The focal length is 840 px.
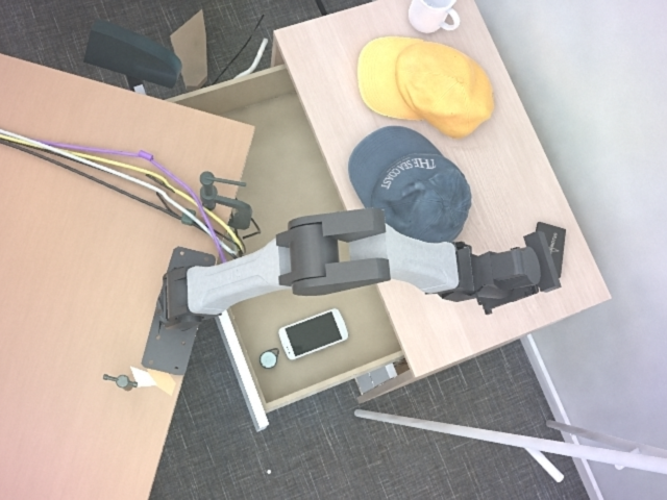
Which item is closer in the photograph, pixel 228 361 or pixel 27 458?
pixel 27 458

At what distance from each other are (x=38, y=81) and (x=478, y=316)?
2.780 feet

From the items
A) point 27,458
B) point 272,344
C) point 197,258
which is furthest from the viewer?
point 272,344

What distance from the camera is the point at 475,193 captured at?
1.549 metres

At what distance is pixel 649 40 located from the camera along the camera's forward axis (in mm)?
1292

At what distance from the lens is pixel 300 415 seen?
2.074m

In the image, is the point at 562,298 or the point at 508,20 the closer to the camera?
the point at 562,298

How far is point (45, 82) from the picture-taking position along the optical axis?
138.7 cm

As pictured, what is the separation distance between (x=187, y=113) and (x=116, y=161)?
0.144 meters

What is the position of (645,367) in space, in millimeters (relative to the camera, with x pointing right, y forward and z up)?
(617, 1643, -232)

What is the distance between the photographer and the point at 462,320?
4.874ft

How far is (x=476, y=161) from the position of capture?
1565mm

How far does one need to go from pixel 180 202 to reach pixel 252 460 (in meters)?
0.885

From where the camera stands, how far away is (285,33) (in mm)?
1583

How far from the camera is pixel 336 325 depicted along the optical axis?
1.630 meters

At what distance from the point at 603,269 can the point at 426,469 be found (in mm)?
721

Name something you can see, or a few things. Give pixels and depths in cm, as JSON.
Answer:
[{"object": "white coat rack", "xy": [652, 459], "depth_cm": 100.6}, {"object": "white smartphone", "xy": [310, 333], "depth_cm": 162.0}, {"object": "white mug", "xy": [431, 9], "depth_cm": 152.7}, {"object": "yellow cap", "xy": [398, 65], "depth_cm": 154.1}]

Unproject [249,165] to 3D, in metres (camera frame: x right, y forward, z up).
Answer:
(-0.169, 1.700, 0.172)
